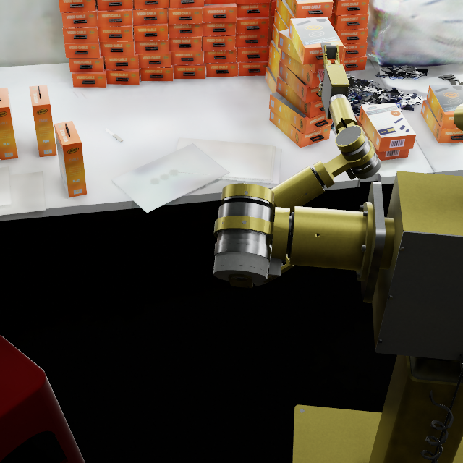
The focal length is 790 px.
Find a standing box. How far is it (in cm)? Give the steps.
Position in the image: (71, 143)
Opposite edges: (66, 121), (76, 196)
Size in the image = √((76 - 66)² + (196 - 121)²) = 76 px
True size ≈ 18.9 cm
Distance = focal length × true size / size in the image = 790 × 18.9 / 76 = 196.5 cm
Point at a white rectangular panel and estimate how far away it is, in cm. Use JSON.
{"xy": [160, 194], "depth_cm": 199.4}
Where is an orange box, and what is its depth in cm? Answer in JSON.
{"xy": [318, 133], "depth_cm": 218.0}
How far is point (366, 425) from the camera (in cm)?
205.1
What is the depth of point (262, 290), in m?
2.801
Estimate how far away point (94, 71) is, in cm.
235.3
